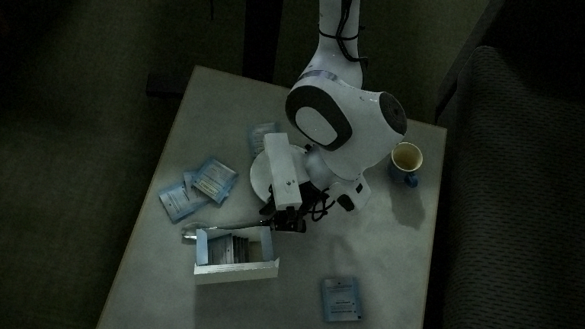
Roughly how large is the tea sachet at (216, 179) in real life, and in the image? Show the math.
True size ≈ 6.7 cm
Endpoints: (201, 169), (229, 189)
Size in pixels = √((229 - 201)² + (189 - 169)²) = 34 px
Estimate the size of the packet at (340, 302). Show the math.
True size ≈ 7.5 cm
Endpoints: (338, 278), (343, 320)
Size in pixels = √((343 - 338)² + (320 - 278)²) = 42 px
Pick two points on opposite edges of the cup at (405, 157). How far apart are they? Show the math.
True size ≈ 7.9 cm
Endpoints: (400, 181), (408, 143)
Size in pixels = √((408 - 400)² + (181 - 143)²) = 39 px
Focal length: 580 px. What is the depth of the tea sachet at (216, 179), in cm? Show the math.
Depth = focal length · true size / size in pixels = 580 · 6.7 / 34 = 114.3 cm
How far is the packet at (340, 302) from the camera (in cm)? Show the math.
Depth = focal length · true size / size in pixels = 580 · 7.5 / 42 = 103.6 cm
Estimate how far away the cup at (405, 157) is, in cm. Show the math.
Depth = focal length · true size / size in pixels = 580 · 7.9 / 39 = 117.5 cm
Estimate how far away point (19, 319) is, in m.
1.415
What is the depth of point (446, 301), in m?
1.203
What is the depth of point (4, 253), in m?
1.482
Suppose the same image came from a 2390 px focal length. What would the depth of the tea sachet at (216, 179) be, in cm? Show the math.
Depth = focal length · true size / size in pixels = 2390 · 6.7 / 34 = 471.0 cm
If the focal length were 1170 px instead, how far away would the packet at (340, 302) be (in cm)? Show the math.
Depth = focal length · true size / size in pixels = 1170 · 7.5 / 42 = 208.9 cm
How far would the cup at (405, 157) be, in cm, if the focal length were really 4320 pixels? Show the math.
Depth = focal length · true size / size in pixels = 4320 · 7.9 / 39 = 875.1 cm
